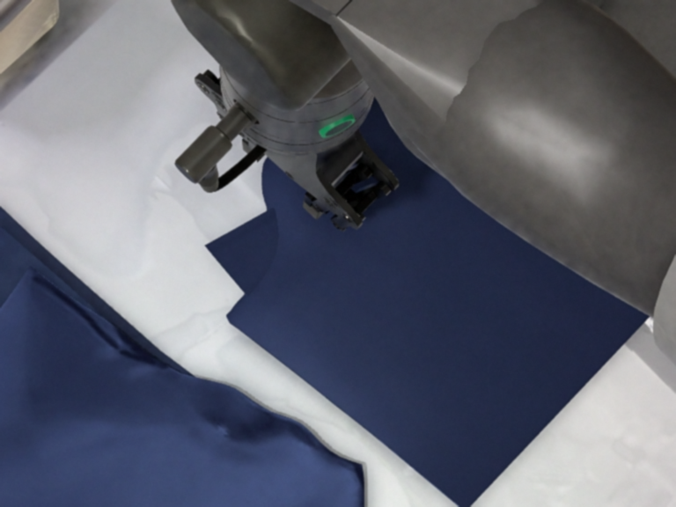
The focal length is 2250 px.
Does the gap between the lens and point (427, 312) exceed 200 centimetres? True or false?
False.

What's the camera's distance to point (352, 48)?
Maybe 64.8 centimetres.

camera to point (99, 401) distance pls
Somewhere near 96.5 centimetres.

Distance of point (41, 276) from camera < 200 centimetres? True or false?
True.

